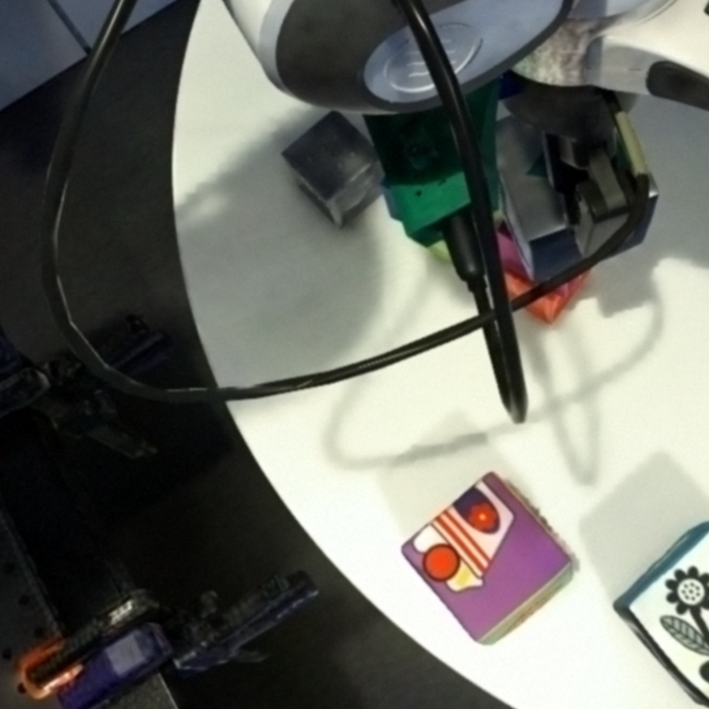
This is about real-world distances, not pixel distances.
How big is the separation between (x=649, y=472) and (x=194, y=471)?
37.16 inches

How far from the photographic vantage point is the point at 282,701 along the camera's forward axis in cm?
139.8

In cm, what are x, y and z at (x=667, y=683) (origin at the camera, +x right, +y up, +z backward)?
(20.3, -21.3, -64.5)

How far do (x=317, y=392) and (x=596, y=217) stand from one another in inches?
12.59

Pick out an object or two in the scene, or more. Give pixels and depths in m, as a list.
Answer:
- gray cube [353,183]: 0.734 m

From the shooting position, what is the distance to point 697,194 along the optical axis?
732 millimetres

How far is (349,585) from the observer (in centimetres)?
142.7

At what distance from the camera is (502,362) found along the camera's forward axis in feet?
1.24

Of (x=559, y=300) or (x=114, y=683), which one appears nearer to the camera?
(x=114, y=683)

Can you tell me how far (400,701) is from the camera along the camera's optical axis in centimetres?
137.3

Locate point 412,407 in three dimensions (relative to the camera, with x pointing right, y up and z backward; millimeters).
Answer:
(42, -38, -723)

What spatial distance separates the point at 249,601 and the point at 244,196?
12.25 inches

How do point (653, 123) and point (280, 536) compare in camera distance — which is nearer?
point (653, 123)

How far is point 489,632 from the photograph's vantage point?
1.952 feet

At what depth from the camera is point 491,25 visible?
304mm

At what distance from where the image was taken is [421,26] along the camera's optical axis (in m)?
0.23

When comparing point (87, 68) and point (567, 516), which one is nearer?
point (87, 68)

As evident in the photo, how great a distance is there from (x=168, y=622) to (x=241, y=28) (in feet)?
1.68
